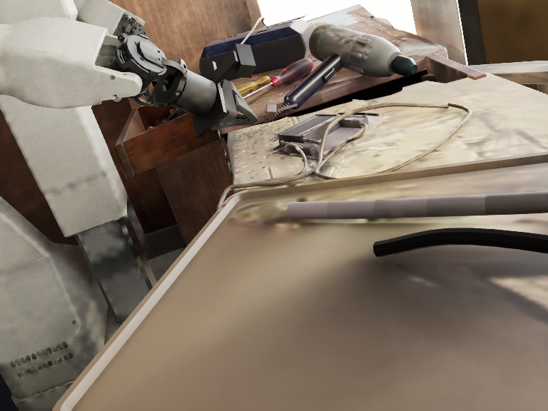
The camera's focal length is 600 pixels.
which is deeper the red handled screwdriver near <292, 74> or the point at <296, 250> The red handled screwdriver near <292, 74> sits farther back.
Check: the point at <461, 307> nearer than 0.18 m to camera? no
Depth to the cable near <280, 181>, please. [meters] The depth is 0.758 m.
